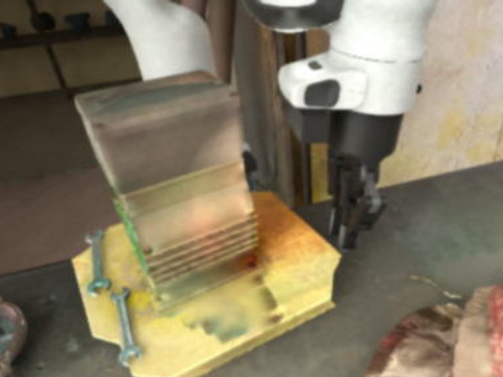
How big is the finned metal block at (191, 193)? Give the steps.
Physical span ≈ 20.5 cm
Edge pixels: (150, 80), (224, 284)
Span in pixels = √((224 − 150)² + (284 − 80)²) = 217 px
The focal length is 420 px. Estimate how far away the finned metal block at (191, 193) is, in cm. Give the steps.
Depth = focal length × physical span / span in pixels = 420 × 20.5 / 217 = 39.7 cm
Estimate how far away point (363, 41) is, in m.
0.35
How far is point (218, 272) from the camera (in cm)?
44.4
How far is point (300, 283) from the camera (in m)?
0.43
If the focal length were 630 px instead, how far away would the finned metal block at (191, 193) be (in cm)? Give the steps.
Depth = focal length × physical span / span in pixels = 630 × 20.5 / 217 = 59.5 cm
